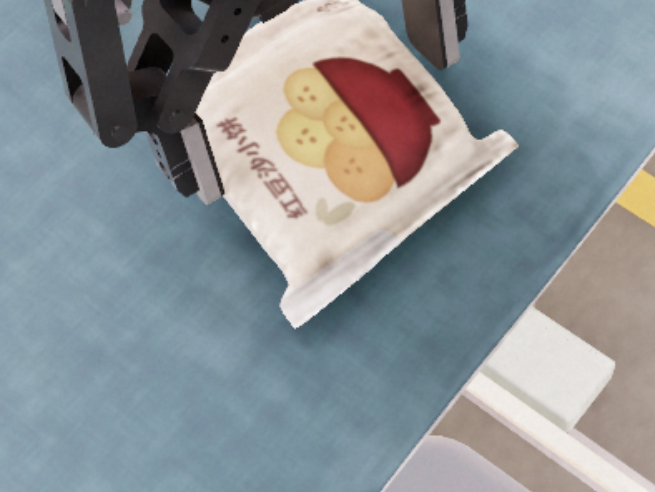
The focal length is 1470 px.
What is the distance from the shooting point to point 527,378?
1.25 m

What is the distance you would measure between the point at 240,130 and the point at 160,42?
5.6cm

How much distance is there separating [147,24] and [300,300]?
0.10 metres

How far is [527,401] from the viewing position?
1253 mm

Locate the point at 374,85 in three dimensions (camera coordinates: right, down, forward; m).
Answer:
(0.016, -0.054, 0.490)

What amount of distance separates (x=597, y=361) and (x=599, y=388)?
2.2 cm

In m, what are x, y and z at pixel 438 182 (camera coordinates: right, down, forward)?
(0.036, -0.021, 0.484)

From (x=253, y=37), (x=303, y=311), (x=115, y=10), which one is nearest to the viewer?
(x=115, y=10)

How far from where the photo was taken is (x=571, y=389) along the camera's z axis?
4.065 ft

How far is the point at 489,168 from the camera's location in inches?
19.11

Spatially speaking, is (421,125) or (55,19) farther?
(421,125)

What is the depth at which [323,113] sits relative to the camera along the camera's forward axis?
485 millimetres

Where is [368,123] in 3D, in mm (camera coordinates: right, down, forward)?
(13, -40, 482)

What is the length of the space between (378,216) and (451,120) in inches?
1.63

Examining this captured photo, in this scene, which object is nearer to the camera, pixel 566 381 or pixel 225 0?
pixel 225 0

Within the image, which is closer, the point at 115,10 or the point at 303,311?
the point at 115,10

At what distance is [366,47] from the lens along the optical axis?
0.50 m

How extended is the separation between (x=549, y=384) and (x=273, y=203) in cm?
80.7

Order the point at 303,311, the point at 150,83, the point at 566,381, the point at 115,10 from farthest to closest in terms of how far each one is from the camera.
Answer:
the point at 566,381, the point at 303,311, the point at 150,83, the point at 115,10

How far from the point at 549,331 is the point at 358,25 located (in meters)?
0.80

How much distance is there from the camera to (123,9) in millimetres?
398

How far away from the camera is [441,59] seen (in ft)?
1.59

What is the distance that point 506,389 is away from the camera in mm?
1266
